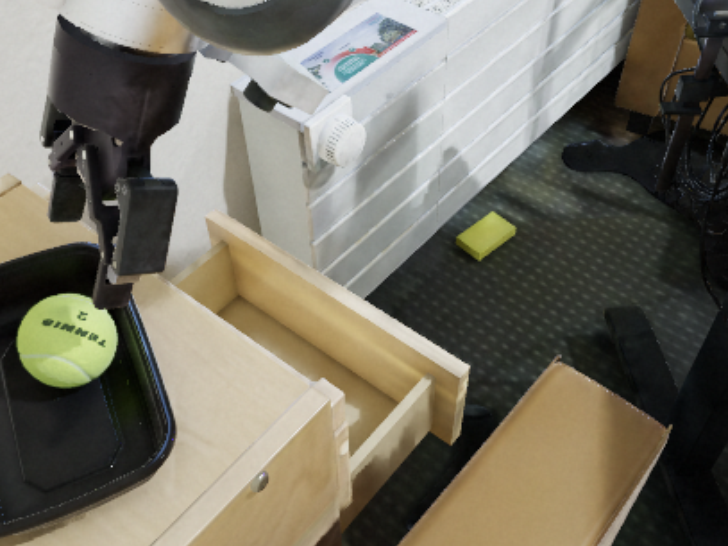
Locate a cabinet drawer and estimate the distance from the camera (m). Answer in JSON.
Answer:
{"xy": [342, 439], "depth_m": 0.651}

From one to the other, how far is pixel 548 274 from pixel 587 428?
1.048m

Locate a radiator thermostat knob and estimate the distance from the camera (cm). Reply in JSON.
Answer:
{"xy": [347, 147], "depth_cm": 102.1}

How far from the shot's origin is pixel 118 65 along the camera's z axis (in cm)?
42.2

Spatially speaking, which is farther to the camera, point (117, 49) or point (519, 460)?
point (519, 460)

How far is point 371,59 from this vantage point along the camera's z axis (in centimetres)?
107.7

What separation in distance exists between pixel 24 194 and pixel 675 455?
1006mm

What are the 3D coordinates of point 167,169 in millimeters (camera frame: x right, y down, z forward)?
(-252, -133, 1037)

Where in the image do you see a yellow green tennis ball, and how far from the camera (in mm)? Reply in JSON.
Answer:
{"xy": [56, 342], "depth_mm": 545}

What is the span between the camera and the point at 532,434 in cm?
60.3

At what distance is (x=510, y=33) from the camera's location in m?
1.320

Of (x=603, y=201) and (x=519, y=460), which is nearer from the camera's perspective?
(x=519, y=460)

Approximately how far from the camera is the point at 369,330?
90.2cm

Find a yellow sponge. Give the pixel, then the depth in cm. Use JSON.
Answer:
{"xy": [489, 228], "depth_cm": 168.5}

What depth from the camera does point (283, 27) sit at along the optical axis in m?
0.302

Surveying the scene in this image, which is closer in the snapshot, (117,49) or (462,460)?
(117,49)

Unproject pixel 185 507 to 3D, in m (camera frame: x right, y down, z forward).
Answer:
(-0.117, 0.154, 0.532)

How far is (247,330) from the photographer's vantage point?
3.402ft

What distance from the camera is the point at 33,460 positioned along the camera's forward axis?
0.552 m

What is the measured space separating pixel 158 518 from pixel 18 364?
0.172 meters

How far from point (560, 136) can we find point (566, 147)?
6.9 cm
